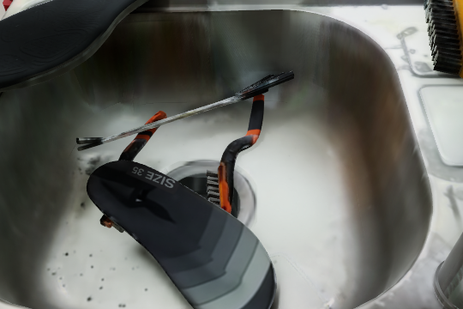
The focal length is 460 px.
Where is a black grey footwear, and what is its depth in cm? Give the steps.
Pixel: (135, 199)
Edges: (158, 262), (217, 205)
Size in the image = sqrt((217 - 158)^2 + (262 - 205)^2) = 82 px
True size ≈ 7.9 cm
Distance from the camera = focal length * true size / size in the image = 460 * 7.9 / 82 = 44.3 cm
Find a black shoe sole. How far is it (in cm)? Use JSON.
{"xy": [63, 26], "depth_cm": 41.5}
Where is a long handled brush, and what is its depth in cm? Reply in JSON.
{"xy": [262, 87], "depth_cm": 49.5}
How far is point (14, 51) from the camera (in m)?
0.393
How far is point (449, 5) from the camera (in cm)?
42.8
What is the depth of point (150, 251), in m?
0.398
